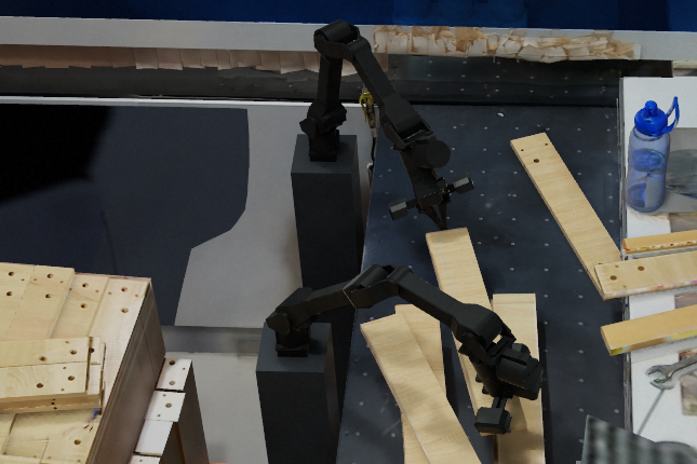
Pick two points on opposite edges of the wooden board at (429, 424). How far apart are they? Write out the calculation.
Real size ≈ 9.2 cm
Edges: (412, 433), (453, 413)
Size in pixels = √((453 − 412)² + (433 − 413)²) = 46 px
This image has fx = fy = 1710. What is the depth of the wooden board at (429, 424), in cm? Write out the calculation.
Distance = focal length × real size / size in pixels = 1710 × 9.2 / 46 = 342.0 cm
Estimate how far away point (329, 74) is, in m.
3.72
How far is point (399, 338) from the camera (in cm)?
346.4
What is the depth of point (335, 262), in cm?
410.3
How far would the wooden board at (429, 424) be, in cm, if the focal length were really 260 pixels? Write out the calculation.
Distance = focal length × real size / size in pixels = 260 × 9.2 / 46 = 52.0 cm
